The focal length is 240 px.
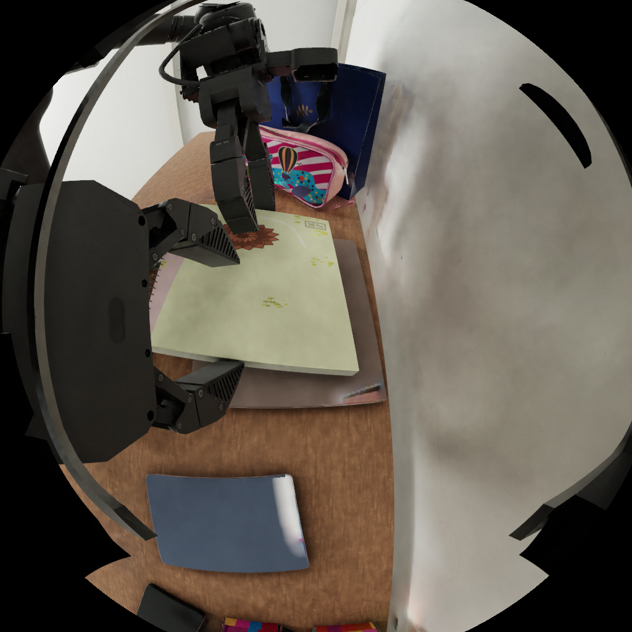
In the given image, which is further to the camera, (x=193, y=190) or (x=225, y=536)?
(x=193, y=190)

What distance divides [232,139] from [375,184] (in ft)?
1.07

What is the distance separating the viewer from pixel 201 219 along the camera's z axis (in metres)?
0.13

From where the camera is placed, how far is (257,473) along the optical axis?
7.56 inches

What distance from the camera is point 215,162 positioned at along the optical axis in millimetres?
163

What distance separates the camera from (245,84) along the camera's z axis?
0.14 meters

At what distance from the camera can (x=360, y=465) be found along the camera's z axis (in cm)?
20.6

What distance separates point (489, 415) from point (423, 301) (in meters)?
0.14

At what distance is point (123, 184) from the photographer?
1.18 meters

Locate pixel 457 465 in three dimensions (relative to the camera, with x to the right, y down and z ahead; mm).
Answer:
(117, 123, 149)

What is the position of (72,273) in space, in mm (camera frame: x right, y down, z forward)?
(-62, -11, 38)

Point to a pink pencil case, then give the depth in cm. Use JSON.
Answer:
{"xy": [315, 184], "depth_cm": 35.2}

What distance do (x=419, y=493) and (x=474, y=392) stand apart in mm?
137

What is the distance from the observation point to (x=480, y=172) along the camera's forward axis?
0.448 ft

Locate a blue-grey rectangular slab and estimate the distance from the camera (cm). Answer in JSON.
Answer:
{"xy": [228, 512], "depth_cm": 15.7}

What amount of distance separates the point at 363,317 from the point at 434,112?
0.864 feet

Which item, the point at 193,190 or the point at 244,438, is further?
the point at 193,190

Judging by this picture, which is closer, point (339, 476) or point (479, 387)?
point (479, 387)

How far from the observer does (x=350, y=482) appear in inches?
7.71
